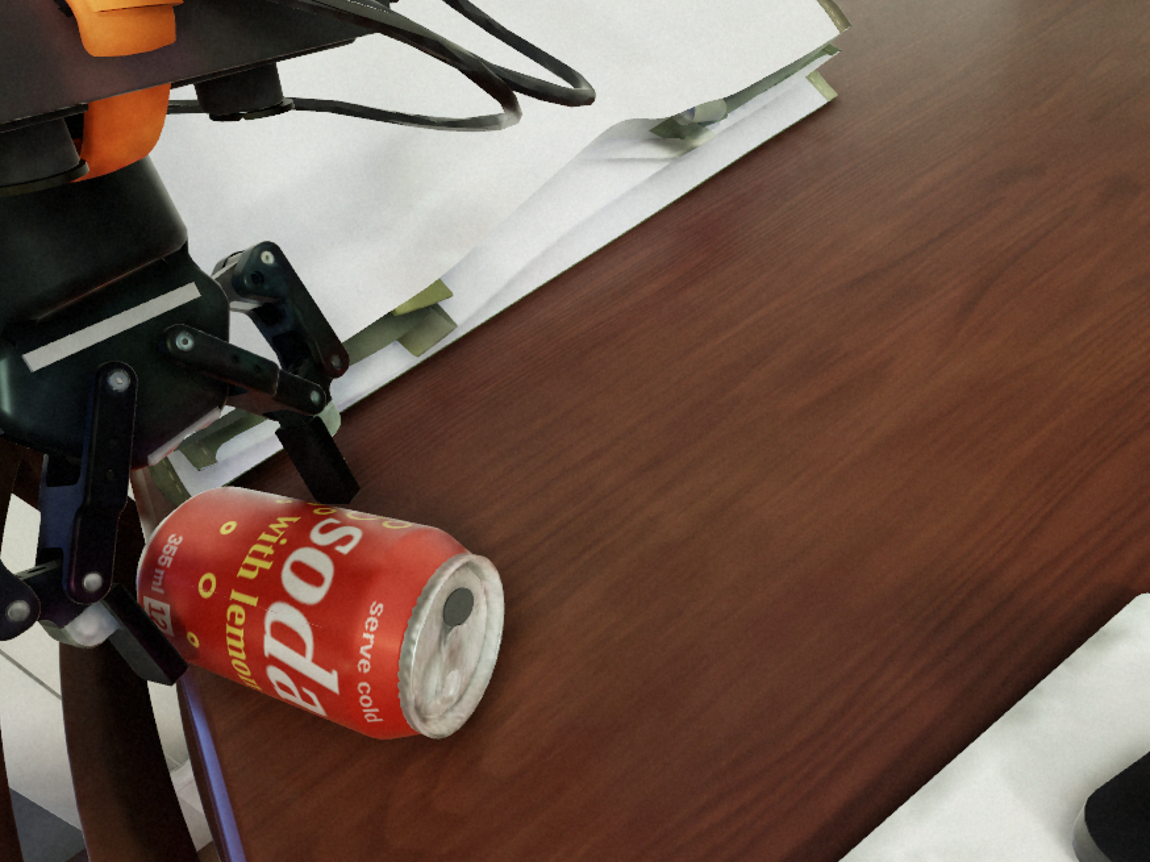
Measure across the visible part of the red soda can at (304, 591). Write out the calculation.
Real size ≈ 12.7 cm
Edges: (154, 530), (493, 669)
Size in the image = sqrt((493 - 154)^2 + (669 - 530)^2) = 366 px
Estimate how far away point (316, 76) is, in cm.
41.7
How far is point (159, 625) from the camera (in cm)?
23.6
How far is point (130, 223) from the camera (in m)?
0.187
